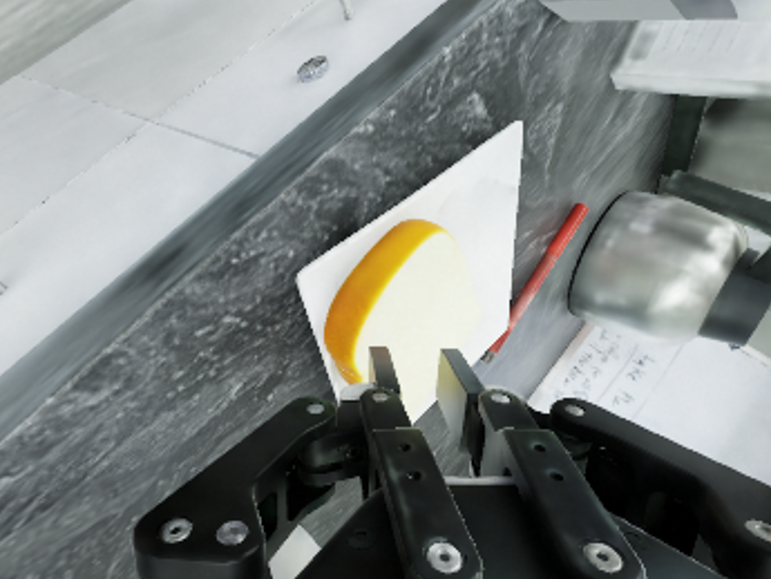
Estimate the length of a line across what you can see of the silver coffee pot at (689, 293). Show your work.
Real span ≈ 17.4 cm
Edges: (658, 348), (718, 183)
Span in pixels = sqrt((718 - 658)^2 + (348 - 183)^2) = 176 px
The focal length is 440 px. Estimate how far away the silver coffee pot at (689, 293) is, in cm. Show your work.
Distance = focal length * real span / span in pixels = 440 * 17.4 / 176 = 43.5 cm
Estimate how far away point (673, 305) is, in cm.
43.6
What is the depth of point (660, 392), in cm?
57.0
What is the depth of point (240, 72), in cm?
33.9
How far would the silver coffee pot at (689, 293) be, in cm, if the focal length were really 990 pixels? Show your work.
Distance = focal length * real span / span in pixels = 990 * 17.4 / 176 = 97.9 cm
